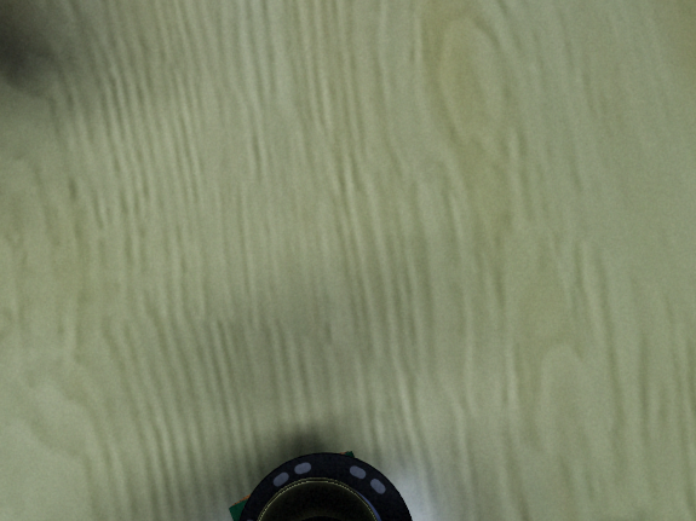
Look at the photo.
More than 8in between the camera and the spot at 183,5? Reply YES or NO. YES
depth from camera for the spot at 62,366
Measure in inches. 8.8in
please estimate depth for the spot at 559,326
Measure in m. 0.239m
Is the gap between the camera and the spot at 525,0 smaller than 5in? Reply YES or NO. NO
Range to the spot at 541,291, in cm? 24.2cm
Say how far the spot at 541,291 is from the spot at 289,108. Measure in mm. 118mm
